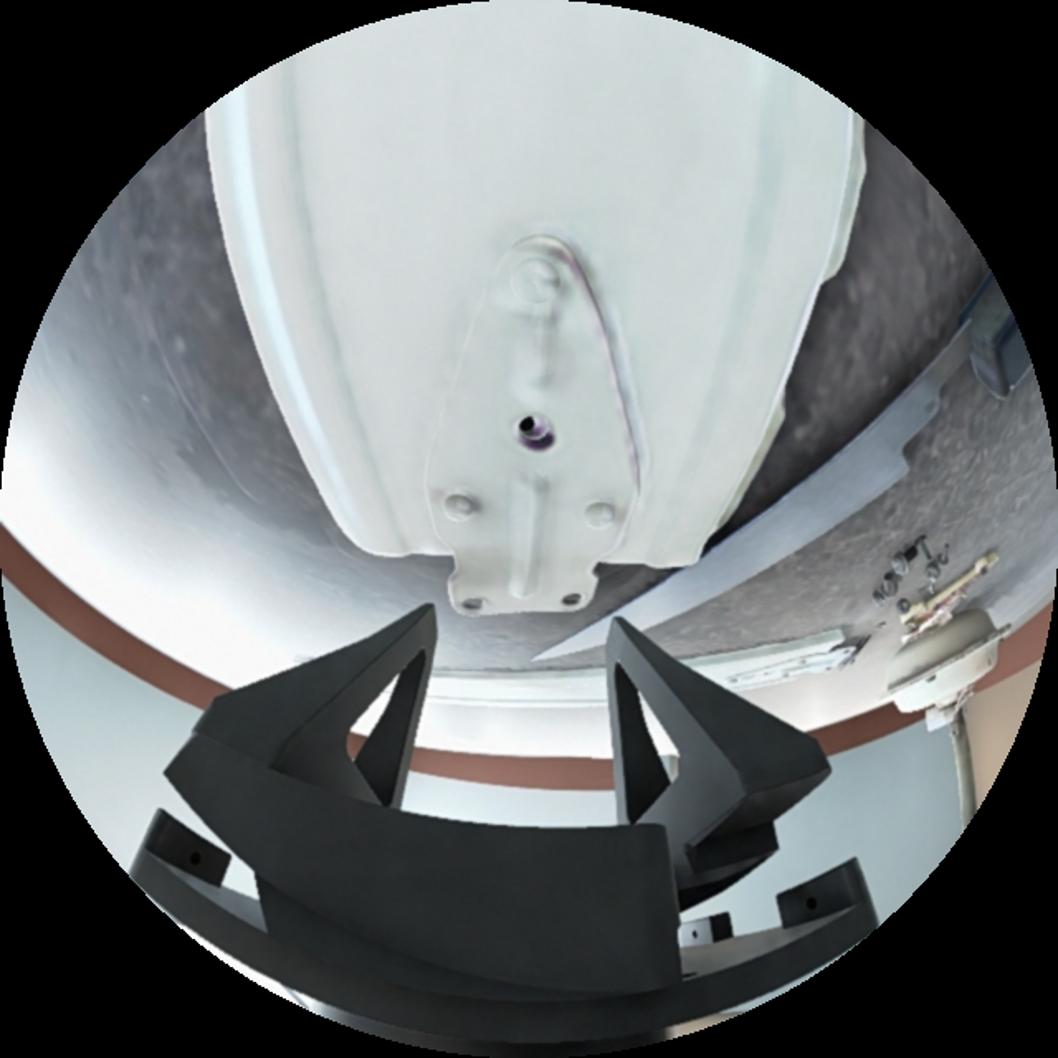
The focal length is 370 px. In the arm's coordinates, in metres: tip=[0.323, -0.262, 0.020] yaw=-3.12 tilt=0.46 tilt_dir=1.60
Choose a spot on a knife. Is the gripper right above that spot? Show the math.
Knife: at (728, 562)
Spot straight below the gripper: (524, 598)
Offset right in the image ≈ 0.065 m
Offset up in the image ≈ 0.020 m
Image right, in the arm's axes = (cos(yaw), sin(yaw)) = (cos(-3.12), sin(-3.12)) = (-1.000, -0.022)
Image up, in the arm's axes = (-sin(yaw), cos(yaw)) = (0.022, -1.000)
Move = offset right × image right + offset up × image up = 0.065 × (-1.000, -0.022) + 0.020 × (0.022, -1.000) = (-0.065, -0.021) m
Goal = tip + move = (0.323, -0.262) + (-0.065, -0.021) = (0.258, -0.283) m
Distance to move = √((-0.065)² + (-0.021)²) = 0.068 m
Lined up (within 0.02 m)? 0.068 ≥ 0.02, so no
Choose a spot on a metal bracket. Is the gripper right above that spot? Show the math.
Metal bracket: at (916, 619)
Spot straight below the gripper: (524, 598)
Offset right in the image ≈ 0.309 m
Offset up in the image ≈ -0.050 m
Image right, in the arm's axes = (cos(yaw), sin(yaw)) = (cos(-3.12), sin(-3.12)) = (-1.000, -0.022)
Image up, in the arm's axes = (-sin(yaw), cos(yaw)) = (0.022, -1.000)
Move = offset right × image right + offset up × image up = 0.309 × (-1.000, -0.022) + (-0.050) × (0.022, -1.000) = (-0.310, 0.043) m
Goal = tip + move = (0.323, -0.262) + (-0.310, 0.043) = (0.013, -0.219) m
Distance to move = √((-0.310)² + 0.043²) = 0.313 m
Lined up (within 0.02 m)? 0.313 ≥ 0.02, so no
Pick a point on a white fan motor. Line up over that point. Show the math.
White fan motor: at (906, 676)
Spot straight below the gripper: (524, 598)
Offset right in the image ≈ 0.384 m
Offset up in the image ≈ -0.122 m
Image right, in the arm's axes = (cos(yaw), sin(yaw)) = (cos(-3.12), sin(-3.12)) = (-1.000, -0.022)
Image up, in the arm's axes = (-sin(yaw), cos(yaw)) = (0.022, -1.000)
Move = offset right × image right + offset up × image up = 0.384 × (-1.000, -0.022) + (-0.122) × (0.022, -1.000) = (-0.387, 0.114) m
Goal = tip + move = (0.323, -0.262) + (-0.387, 0.114) = (-0.064, -0.148) m
Distance to move = √((-0.387)² + 0.114²) = 0.403 m
Lined up already (within 0.02 m)? 0.403 ≥ 0.02, so no
